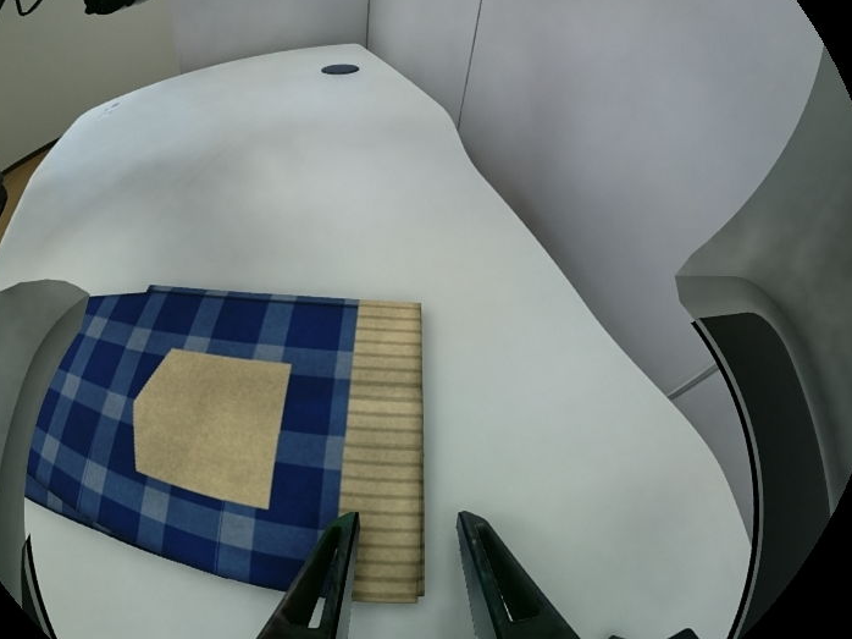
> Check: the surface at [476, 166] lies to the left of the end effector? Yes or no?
No
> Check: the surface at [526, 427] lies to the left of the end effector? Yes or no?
No
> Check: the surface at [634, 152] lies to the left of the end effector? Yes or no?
No
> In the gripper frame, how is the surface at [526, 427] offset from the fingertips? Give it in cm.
right: 5.8, up: 1.4, forward: 4.6
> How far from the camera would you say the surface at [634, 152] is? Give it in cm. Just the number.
18.6
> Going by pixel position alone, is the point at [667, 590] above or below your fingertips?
Below
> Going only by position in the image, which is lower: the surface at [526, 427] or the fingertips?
The fingertips
